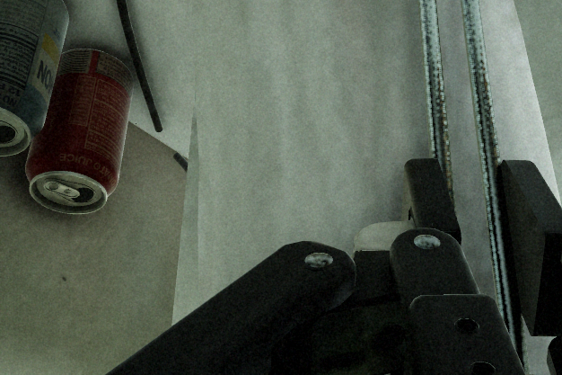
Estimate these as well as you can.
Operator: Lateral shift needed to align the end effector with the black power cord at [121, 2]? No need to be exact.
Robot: Left by 7 inches
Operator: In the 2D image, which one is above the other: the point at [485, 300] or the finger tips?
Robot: The finger tips
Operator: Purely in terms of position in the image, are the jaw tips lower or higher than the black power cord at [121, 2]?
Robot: Lower
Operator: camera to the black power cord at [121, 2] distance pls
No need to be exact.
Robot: 22 inches
